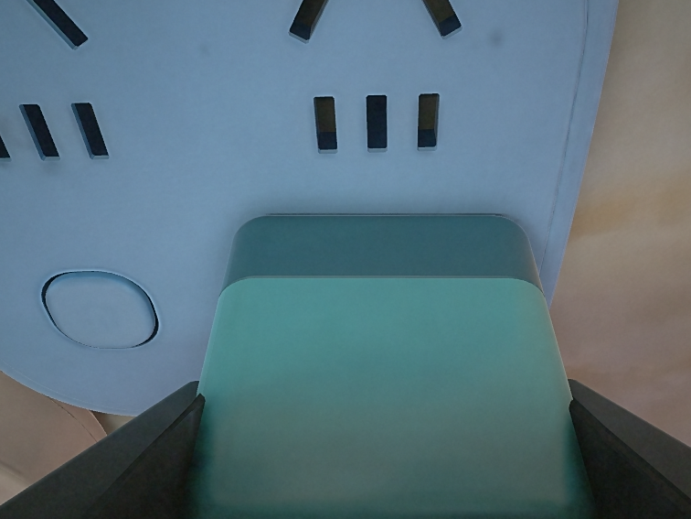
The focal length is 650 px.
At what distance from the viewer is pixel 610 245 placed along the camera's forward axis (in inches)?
5.17

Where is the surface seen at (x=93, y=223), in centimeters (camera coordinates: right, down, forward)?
(-3.5, -0.5, 9.1)

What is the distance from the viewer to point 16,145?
0.084 meters

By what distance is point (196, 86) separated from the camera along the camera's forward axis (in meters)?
0.078

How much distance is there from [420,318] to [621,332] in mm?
95

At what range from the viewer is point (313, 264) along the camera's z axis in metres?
0.079

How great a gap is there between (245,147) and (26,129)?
1.06 inches

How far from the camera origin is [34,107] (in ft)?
0.276

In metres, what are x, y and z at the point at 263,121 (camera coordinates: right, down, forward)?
(-0.010, -0.017, 0.081)

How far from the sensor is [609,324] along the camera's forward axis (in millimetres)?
146

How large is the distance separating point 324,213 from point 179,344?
0.120 ft

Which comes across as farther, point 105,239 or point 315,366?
point 105,239

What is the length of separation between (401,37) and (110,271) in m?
0.054

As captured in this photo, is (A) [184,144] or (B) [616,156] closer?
(A) [184,144]

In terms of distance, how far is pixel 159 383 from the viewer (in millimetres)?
114

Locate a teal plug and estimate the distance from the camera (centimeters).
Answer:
(382, 459), 5.9 centimeters

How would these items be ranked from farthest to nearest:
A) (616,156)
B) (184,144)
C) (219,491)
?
(616,156), (184,144), (219,491)

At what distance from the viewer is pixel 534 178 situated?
85 millimetres
